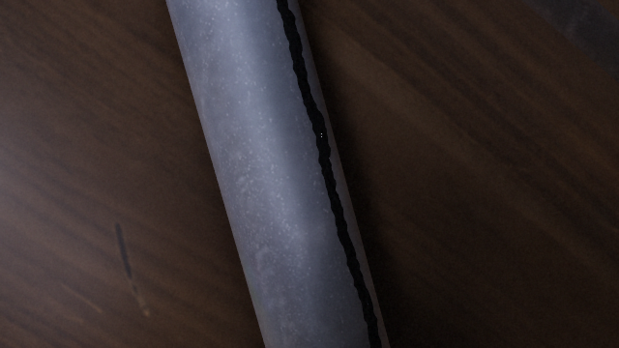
> Tell me the distance between the spot at pixel (295, 266) and the spot at pixel (418, 182). Report lengths in metres.
0.082
> Compared with the spot at pixel (535, 44), is the spot at pixel (359, 255) farther from the camera?
no
> Guess how far the spot at pixel (364, 230) is from the lens. Report lengths in metres.
0.271
> Which is farther away in this picture, the spot at pixel (418, 182) or the spot at pixel (295, 266)?
spot at pixel (418, 182)
> What's the 3D distance the spot at pixel (535, 44) to the spot at pixel (408, 114)? Report lengths in metres.
0.068
